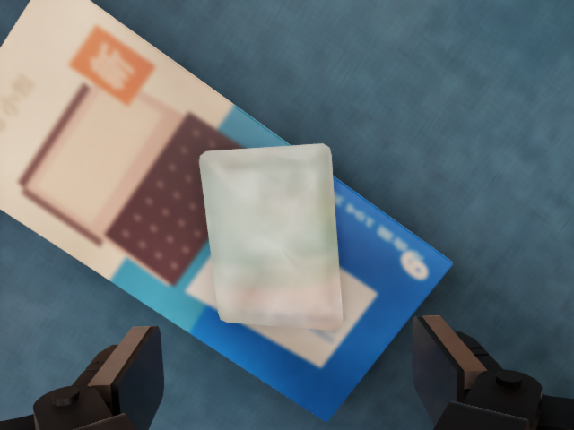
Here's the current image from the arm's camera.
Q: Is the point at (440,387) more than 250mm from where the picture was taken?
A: No.
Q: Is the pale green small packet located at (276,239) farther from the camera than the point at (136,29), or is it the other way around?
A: point at (136,29)
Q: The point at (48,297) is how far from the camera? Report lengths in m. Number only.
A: 0.280
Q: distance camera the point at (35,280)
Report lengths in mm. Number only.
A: 278
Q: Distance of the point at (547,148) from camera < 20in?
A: Yes.
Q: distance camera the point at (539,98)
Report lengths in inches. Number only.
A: 10.7
